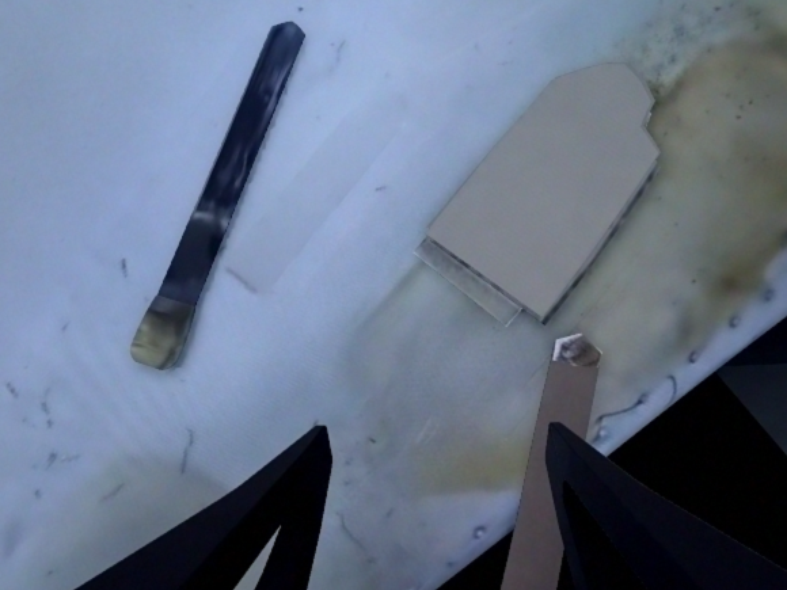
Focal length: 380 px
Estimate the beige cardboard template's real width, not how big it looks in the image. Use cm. 7.7
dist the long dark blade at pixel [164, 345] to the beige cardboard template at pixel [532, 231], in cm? 20.7
